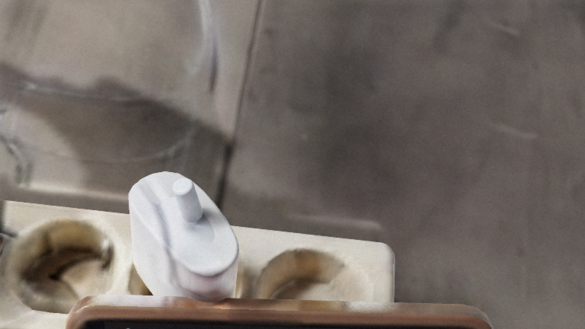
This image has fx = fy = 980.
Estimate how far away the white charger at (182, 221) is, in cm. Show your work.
Real size ≈ 4.2 cm
Edge pixels: (179, 174), (189, 297)
Size in pixels = √((189 - 179)² + (297 - 174)²) = 123 px
Distance = focal length · real size / size in pixels = 980 · 4.2 / 123 = 33.5 cm
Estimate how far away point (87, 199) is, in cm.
43.3
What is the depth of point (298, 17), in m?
0.51
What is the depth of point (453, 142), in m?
0.47
